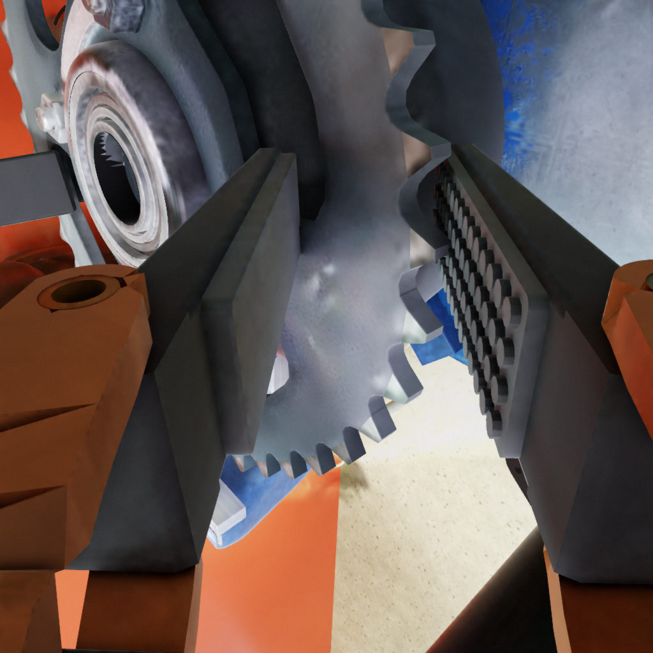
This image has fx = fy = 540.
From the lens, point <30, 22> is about 17.0 cm away.
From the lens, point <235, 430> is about 6.0 cm away.
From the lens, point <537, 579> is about 51.2 cm away.
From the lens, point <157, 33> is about 12.2 cm away.
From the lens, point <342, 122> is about 9.2 cm away.
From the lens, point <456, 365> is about 149.0 cm away.
